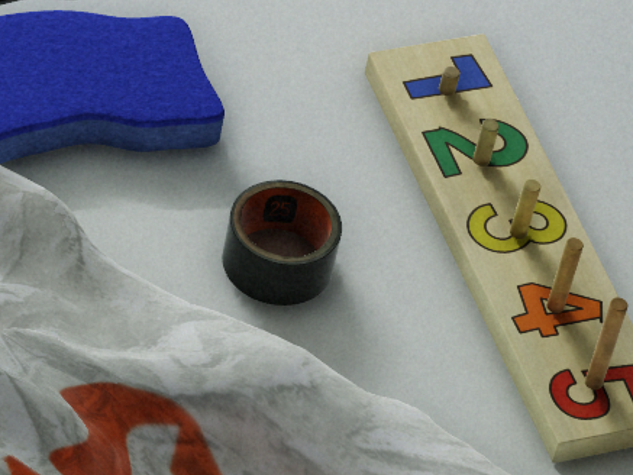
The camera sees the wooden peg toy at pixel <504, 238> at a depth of 170 cm.
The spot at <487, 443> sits 164 cm from the camera.
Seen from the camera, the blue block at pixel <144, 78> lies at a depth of 172 cm.
